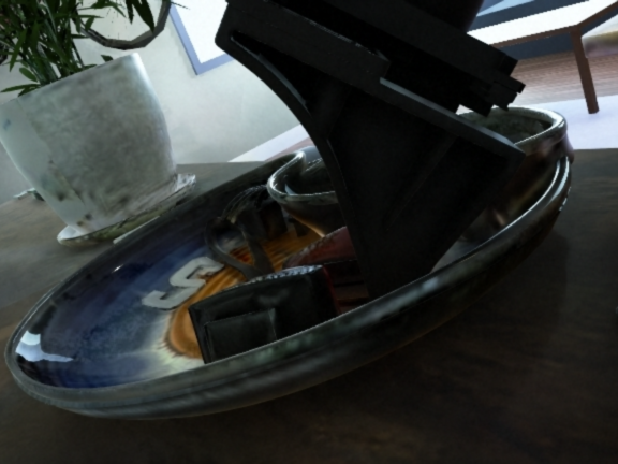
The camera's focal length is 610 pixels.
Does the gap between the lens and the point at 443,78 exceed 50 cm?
no
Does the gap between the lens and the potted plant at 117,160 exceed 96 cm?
no
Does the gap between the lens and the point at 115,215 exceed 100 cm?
no
